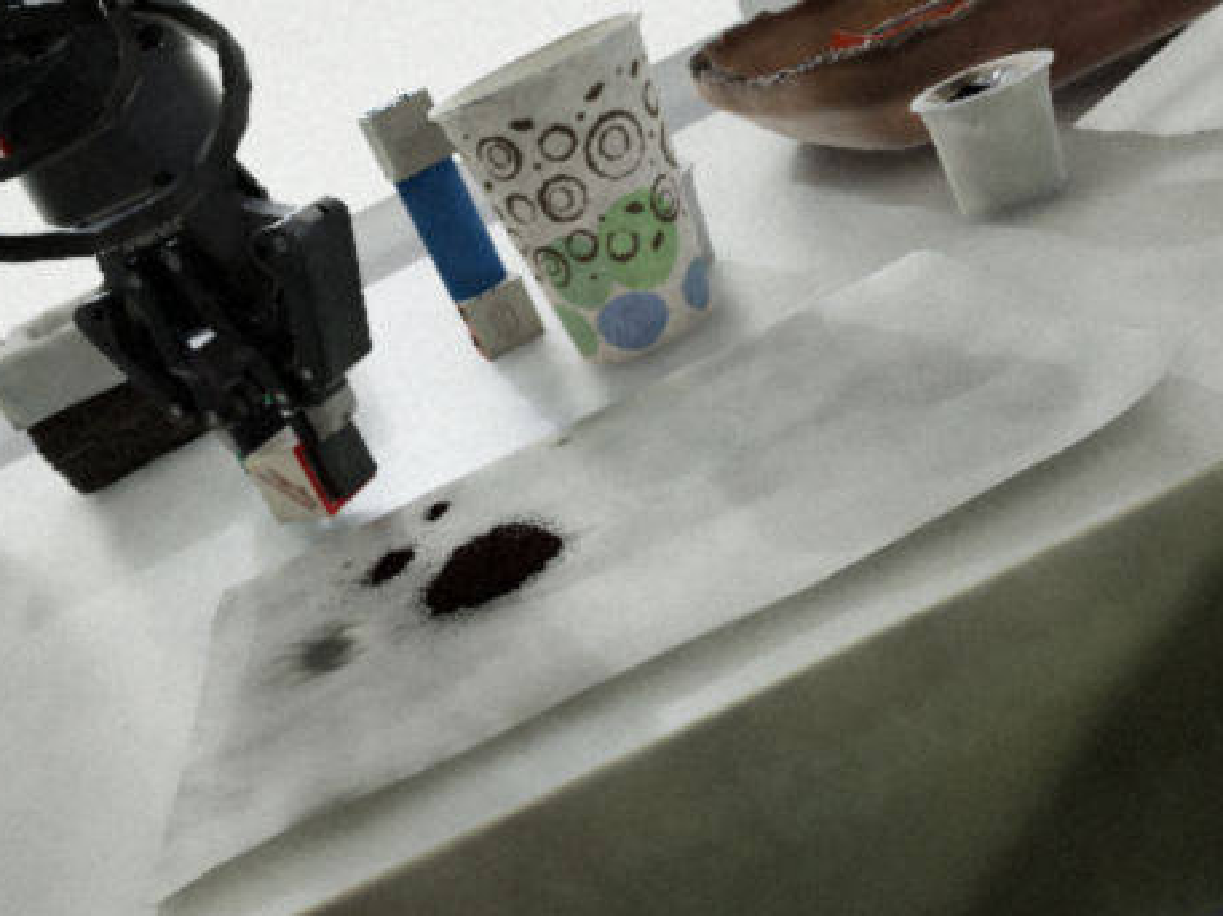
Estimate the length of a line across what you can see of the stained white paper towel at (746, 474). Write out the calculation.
True size ≈ 27.7 cm
Edges: (184, 750), (1075, 313)
Size in the image = √((1075 - 184)² + (750 - 313)²) = 992 px
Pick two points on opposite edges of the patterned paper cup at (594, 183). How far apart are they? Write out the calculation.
True size ≈ 13.5 cm
Edges: (529, 53), (672, 339)
Size in the image = √((672 - 529)² + (339 - 53)²) = 320 px
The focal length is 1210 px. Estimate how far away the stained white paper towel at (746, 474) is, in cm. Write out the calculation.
Depth = focal length × true size / size in the image = 1210 × 27.7 / 992 = 33.8 cm
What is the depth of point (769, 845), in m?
0.273
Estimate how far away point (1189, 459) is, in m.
0.263
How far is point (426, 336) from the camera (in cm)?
65.7
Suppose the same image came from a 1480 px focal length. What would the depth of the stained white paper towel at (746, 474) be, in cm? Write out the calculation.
Depth = focal length × true size / size in the image = 1480 × 27.7 / 992 = 41.3 cm
